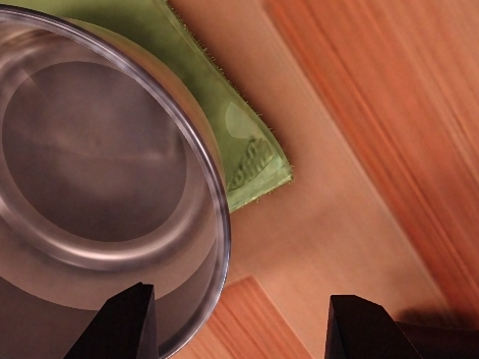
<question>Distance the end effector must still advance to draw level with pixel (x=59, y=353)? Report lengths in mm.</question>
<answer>Approx. 35 mm.</answer>
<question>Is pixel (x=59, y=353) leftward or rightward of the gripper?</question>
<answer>Left.</answer>
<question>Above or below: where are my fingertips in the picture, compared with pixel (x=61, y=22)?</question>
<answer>Below.</answer>
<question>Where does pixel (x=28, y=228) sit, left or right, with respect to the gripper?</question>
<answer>Left.</answer>
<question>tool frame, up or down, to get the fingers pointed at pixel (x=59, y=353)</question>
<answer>Down.</answer>
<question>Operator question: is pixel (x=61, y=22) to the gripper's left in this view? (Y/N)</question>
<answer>Y.</answer>
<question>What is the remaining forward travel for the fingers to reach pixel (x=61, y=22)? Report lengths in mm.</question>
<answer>Approx. 24 mm.</answer>
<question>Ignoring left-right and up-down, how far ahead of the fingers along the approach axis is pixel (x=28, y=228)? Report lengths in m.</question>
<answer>Approx. 0.077 m.</answer>
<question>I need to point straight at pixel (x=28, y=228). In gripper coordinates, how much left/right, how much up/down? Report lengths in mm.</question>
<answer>Left by 83 mm, down by 19 mm.</answer>
